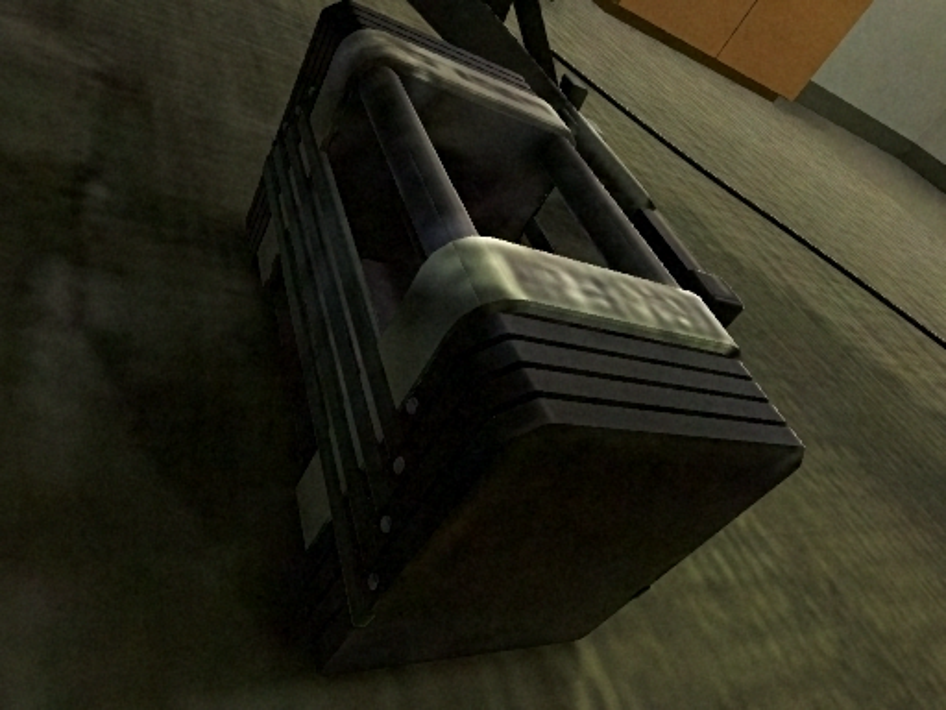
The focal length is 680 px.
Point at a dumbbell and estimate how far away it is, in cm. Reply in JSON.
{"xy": [497, 379], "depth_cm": 19.4}
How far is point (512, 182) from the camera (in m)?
0.39
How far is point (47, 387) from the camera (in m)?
0.30
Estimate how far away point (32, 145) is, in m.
0.41
